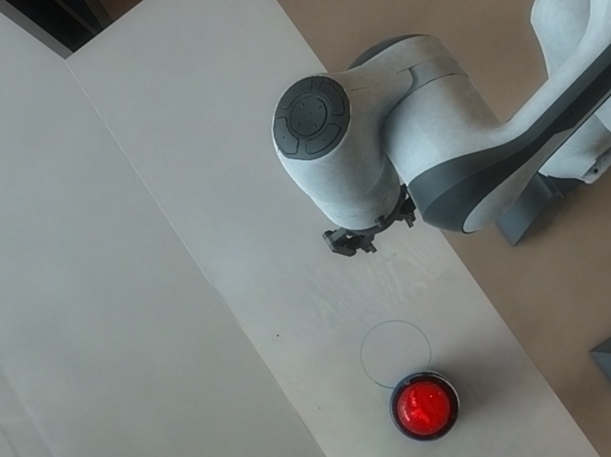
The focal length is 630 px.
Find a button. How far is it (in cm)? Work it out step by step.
Location: (426, 392)
Endpoints: (399, 381), (449, 431)
Apparent span = √((449 - 399)² + (431 - 381)²) = 71 px
Actual span ≈ 10.8 cm
Depth = focal length · actual span / apparent span = 630 · 10.8 / 71 = 95.8 cm
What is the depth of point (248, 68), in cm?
112.7
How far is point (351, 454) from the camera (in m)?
1.073
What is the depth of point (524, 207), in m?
1.377
